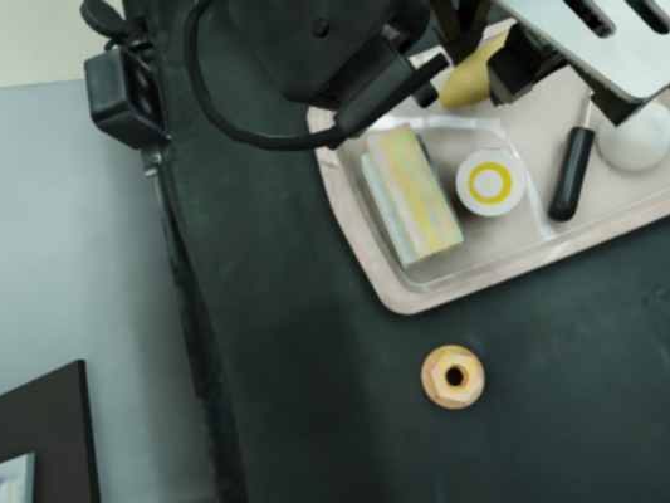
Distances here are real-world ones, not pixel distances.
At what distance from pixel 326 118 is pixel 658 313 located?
222mm

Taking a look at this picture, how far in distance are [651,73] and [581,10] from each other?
0.040 m

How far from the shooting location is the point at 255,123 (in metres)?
0.330

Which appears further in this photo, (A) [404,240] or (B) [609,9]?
(A) [404,240]

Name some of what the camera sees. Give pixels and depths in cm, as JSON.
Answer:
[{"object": "toy knife", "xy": [567, 204], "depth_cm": 28.4}, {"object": "orange toy nut", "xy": [464, 356], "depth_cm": 27.7}]

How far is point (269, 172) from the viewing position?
32.2cm

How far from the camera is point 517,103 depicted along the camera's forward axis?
31.7 cm

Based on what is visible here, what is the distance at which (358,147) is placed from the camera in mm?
319

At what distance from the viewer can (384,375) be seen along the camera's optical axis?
0.954ft

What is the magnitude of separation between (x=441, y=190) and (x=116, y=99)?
191mm

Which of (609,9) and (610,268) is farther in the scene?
(610,268)

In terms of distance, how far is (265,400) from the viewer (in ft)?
0.958

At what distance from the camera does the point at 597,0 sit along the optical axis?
0.166m

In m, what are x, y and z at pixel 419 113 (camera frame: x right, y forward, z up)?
(0.053, 0.321, 0.087)

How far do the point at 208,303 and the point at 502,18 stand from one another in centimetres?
26.3

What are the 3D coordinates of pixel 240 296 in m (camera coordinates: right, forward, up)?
(-0.057, 0.306, -0.027)

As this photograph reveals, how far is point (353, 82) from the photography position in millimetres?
148
